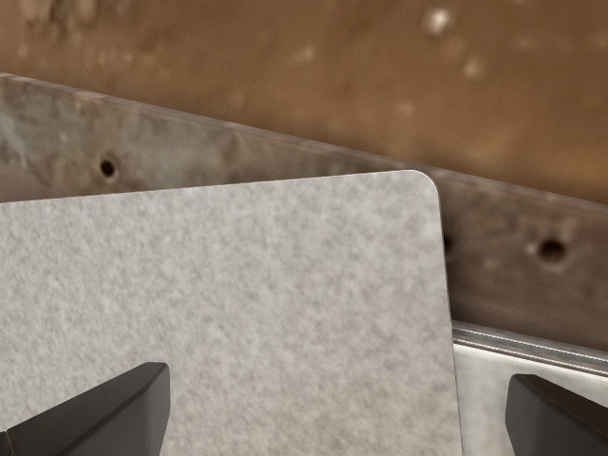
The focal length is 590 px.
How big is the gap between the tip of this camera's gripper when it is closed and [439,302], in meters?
0.03

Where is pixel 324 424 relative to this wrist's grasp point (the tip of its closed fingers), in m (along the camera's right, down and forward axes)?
(-0.001, 0.018, 0.039)

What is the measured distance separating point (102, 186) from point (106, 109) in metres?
0.03

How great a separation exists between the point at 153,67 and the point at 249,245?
75mm

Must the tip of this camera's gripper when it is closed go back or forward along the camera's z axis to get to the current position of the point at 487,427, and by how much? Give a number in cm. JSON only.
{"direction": "forward", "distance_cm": 2.0}

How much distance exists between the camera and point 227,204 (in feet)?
0.48

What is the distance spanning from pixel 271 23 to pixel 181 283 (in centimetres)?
7.5

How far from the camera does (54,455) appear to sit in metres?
0.07

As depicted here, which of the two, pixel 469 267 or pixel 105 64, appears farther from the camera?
pixel 105 64

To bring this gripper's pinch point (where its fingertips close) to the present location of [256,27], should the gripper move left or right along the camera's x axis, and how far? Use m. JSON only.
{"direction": "left", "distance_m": 0.019}

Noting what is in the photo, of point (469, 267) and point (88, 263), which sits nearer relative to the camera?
point (469, 267)

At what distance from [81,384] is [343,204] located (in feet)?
0.38

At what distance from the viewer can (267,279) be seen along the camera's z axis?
147 mm

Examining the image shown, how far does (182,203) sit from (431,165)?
0.213 ft

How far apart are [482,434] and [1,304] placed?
0.16 meters

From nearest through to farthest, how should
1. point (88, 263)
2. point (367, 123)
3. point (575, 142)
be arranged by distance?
point (575, 142) < point (367, 123) < point (88, 263)

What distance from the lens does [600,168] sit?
13.0 centimetres

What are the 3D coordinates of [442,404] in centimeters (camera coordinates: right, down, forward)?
(3.1, 3.9, 13.1)

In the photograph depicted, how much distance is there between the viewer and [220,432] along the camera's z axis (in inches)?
6.53

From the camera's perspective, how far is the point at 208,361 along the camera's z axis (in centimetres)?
16.2

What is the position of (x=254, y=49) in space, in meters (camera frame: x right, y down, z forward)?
(-0.014, -0.050, 0.166)

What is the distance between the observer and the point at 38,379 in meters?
0.20

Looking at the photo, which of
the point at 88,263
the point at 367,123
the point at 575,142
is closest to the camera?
the point at 575,142

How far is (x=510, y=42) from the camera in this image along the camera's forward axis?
0.13 meters

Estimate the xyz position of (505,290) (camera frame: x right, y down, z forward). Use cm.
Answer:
(4.7, 1.4, 13.6)

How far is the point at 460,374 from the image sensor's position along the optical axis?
5.08 inches

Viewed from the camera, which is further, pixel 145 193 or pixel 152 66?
pixel 152 66
